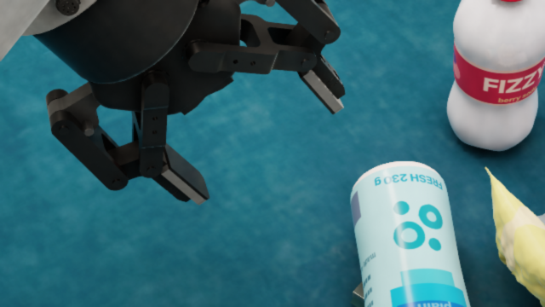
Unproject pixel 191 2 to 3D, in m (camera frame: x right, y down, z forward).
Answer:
(-0.036, -0.067, 0.450)

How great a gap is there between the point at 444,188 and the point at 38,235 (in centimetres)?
27.5

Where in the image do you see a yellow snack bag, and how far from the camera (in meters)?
(517,228), 0.551 meters

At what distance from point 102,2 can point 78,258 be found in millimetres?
290

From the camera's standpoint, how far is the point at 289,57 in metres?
0.501

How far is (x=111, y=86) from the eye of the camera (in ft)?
1.588

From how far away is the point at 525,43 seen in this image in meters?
0.618

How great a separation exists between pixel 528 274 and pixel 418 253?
0.064 meters

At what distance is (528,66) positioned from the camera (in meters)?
0.634

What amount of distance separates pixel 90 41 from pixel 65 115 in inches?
2.72

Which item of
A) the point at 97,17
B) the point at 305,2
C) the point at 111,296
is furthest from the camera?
the point at 111,296

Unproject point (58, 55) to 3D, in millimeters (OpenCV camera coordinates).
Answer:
(-96, -44, 451)

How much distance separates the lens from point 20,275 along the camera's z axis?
2.188ft

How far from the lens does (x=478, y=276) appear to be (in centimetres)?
64.1

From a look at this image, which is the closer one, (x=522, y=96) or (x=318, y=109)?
(x=522, y=96)

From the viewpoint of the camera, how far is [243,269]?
657 millimetres

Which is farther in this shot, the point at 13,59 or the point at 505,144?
the point at 13,59

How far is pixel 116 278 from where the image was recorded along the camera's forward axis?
0.660 m
